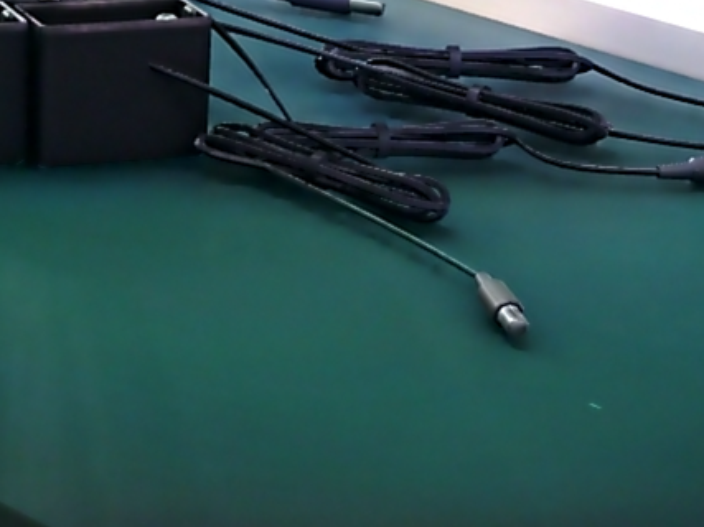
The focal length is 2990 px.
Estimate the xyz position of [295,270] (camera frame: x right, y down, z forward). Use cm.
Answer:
(-1.4, 0.2, 74.0)

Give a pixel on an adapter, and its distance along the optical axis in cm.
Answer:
[66, 73], 80.0 cm

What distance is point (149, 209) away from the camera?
0.78 metres

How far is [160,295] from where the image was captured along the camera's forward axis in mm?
718

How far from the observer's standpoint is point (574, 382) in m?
0.68

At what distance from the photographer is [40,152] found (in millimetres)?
805

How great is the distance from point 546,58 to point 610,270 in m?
0.17

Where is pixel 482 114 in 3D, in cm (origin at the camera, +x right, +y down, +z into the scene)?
(3.8, -4.3, 86.1)

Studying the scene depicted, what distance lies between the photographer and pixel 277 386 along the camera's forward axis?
665 mm

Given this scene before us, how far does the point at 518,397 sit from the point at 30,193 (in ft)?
0.59

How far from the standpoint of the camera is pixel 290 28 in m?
0.90

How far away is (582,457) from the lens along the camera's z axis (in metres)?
0.63

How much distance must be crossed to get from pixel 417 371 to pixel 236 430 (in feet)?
0.19

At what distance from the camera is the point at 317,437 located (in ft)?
2.09
